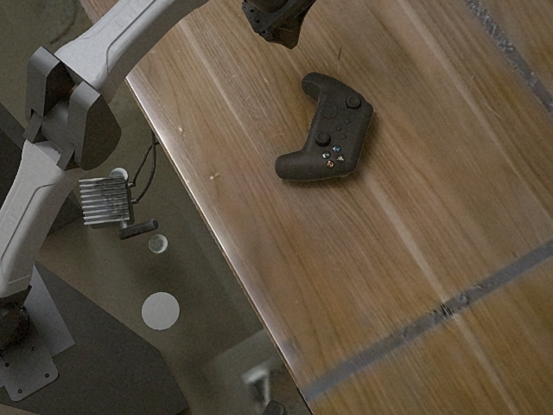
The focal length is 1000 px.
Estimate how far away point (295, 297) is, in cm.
130.8
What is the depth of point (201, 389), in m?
2.154
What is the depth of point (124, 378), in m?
1.627
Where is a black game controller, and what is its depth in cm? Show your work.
Location: (349, 115)
Edge pixels: (310, 180), (342, 82)
Size in the image = √((342 - 310)² + (180 - 82)²) = 103 px
Real size ≈ 14.1 cm
Distance from the camera = focal length · real size / size in the image = 1000 · 14.1 / 103 = 136.9 cm
